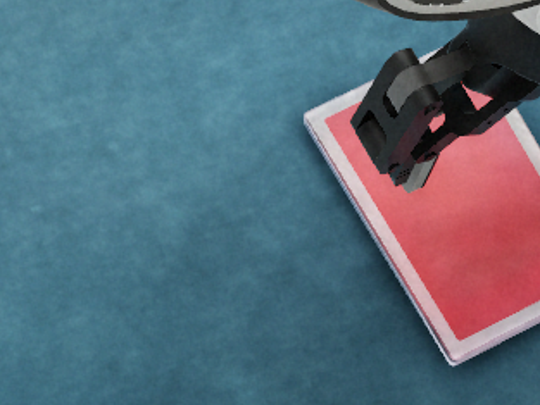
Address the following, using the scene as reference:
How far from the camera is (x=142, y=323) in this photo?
1.35m

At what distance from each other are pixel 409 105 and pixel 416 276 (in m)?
0.17

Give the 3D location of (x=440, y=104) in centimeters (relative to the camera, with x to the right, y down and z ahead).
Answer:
(6.4, -3.7, 119.5)

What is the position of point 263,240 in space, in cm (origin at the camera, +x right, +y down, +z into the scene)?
(-0.3, 1.6, 136.0)

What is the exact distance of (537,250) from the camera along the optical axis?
1.35 m

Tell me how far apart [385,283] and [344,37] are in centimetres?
11.4

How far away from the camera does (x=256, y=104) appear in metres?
1.38

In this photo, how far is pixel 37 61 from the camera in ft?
4.55

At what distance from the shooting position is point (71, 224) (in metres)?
1.36

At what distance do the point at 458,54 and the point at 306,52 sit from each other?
0.19 m

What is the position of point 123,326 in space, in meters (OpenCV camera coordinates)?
(-0.062, 0.052, 1.347)

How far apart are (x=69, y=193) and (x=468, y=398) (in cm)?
19.2

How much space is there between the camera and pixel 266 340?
1.35 meters

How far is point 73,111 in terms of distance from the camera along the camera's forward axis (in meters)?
1.38

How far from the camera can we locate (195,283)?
135.4 cm

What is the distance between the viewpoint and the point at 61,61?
138.6 centimetres
